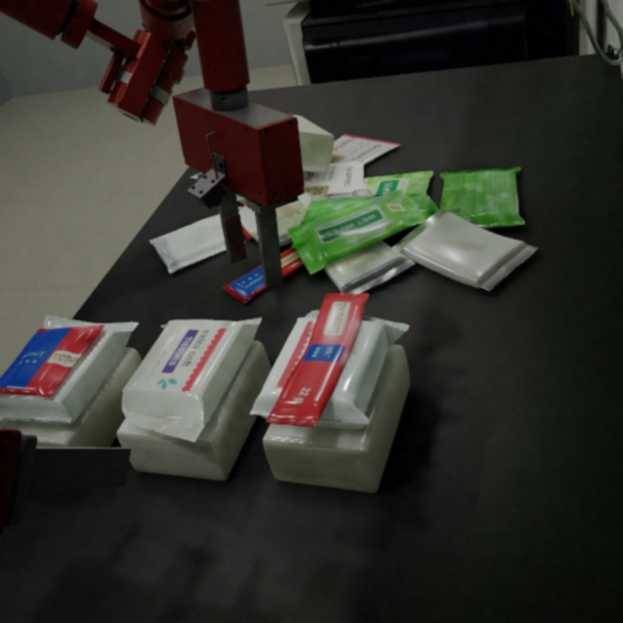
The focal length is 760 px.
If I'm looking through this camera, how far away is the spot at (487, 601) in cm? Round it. 48
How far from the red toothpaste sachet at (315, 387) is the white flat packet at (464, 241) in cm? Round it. 31
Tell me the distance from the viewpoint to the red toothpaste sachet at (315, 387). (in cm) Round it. 54
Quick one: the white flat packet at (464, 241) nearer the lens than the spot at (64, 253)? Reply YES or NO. YES
